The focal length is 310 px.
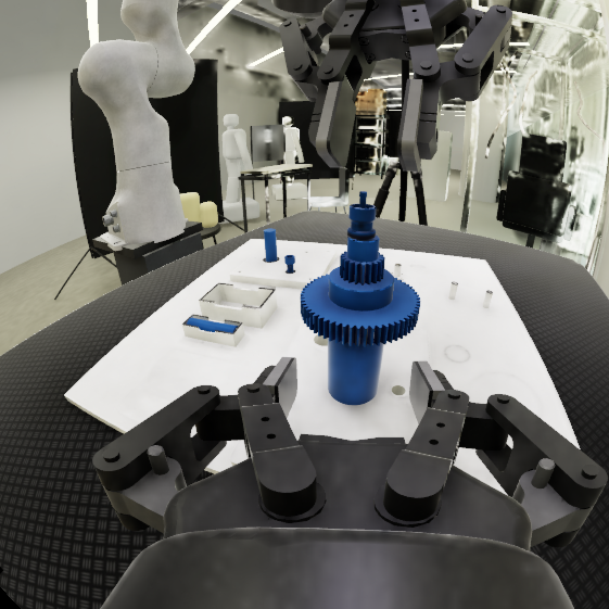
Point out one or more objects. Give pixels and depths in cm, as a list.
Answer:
- small blue gear (359,262): 14.1 cm
- large blue gear (337,317): 13.9 cm

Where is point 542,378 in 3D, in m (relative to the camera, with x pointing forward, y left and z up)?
(0.192, -0.190, -0.063)

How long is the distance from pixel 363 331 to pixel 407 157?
2.97 inches

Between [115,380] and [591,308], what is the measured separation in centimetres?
54.0

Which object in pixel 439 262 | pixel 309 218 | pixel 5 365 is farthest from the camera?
pixel 309 218

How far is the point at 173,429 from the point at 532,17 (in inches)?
74.13

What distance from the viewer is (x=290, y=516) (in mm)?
53

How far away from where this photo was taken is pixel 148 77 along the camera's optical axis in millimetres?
384

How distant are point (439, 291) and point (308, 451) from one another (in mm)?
299

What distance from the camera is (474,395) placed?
19.0cm

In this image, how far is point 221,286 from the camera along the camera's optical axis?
1.038ft

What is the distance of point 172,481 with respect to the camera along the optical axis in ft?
0.229

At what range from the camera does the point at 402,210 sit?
2.571ft

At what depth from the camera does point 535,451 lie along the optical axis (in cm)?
6.3

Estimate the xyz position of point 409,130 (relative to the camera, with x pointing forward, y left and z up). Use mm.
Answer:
(99, -39, 66)

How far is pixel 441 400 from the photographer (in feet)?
0.326

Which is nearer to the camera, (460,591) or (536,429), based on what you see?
(460,591)

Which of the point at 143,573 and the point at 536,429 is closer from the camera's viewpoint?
the point at 143,573
